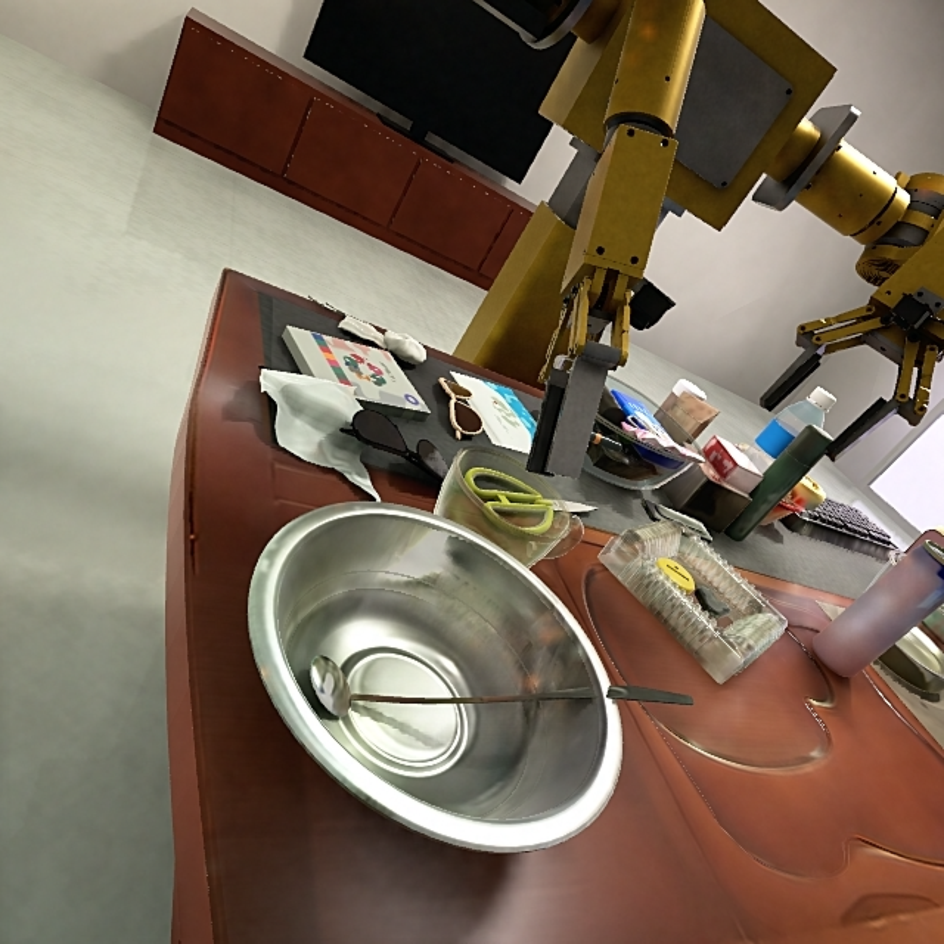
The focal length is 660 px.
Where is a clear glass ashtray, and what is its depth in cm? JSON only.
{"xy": [640, 546], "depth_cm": 68.8}
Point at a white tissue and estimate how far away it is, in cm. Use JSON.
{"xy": [320, 407], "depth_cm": 58.3}
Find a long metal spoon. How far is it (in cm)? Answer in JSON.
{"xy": [337, 691], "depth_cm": 37.3}
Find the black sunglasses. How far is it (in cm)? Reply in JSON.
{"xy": [363, 424], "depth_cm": 57.6}
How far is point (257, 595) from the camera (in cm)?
32.5
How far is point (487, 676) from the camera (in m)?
0.447
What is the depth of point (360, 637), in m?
0.426
